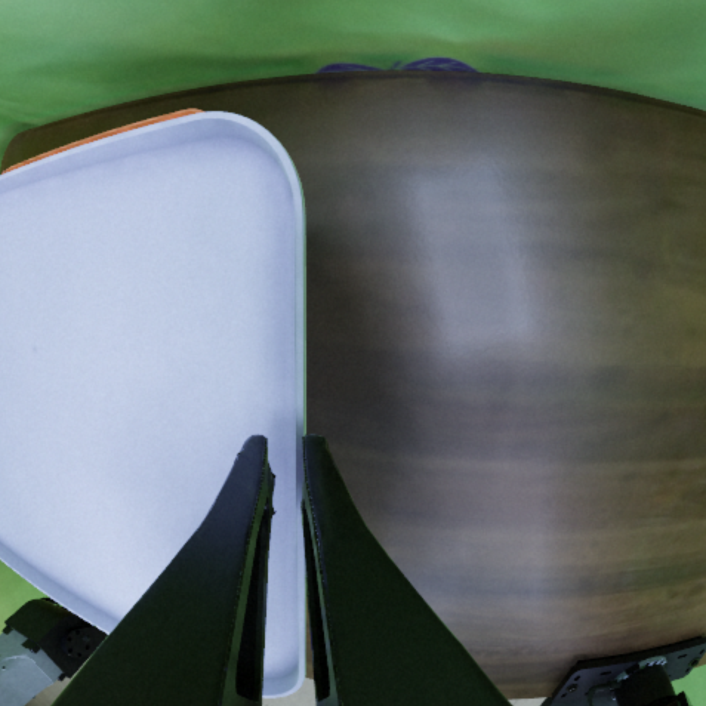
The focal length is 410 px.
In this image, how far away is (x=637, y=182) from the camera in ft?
0.765

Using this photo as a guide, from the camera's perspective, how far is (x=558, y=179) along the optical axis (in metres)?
0.245

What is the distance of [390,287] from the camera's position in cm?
28.1

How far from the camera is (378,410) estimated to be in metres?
0.299

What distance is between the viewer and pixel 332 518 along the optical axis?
0.066 meters

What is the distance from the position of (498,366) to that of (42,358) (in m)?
0.271

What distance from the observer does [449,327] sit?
27.9 centimetres

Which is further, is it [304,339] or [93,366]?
[93,366]

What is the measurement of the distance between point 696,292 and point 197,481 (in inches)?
13.73

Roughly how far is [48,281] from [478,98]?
289 mm

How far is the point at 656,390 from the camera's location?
0.259 metres

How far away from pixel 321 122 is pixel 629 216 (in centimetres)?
24.1

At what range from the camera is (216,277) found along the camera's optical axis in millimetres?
110

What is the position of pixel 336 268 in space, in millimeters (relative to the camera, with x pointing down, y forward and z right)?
(-60, 285, -11)

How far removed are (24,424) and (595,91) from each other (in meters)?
0.417

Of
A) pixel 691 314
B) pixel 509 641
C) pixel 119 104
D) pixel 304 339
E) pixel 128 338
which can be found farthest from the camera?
pixel 509 641

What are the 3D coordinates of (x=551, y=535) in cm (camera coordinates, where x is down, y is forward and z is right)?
(15.6, 29.4, 16.7)

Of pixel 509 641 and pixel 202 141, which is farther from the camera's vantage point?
pixel 509 641

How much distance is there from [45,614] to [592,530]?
1.692 ft

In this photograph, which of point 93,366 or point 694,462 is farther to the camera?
point 694,462

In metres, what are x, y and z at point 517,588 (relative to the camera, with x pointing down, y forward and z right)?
(0.215, 0.309, 0.151)

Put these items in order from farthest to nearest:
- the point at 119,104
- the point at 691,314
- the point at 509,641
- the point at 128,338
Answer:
the point at 509,641
the point at 119,104
the point at 691,314
the point at 128,338

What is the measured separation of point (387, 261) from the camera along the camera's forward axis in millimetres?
278
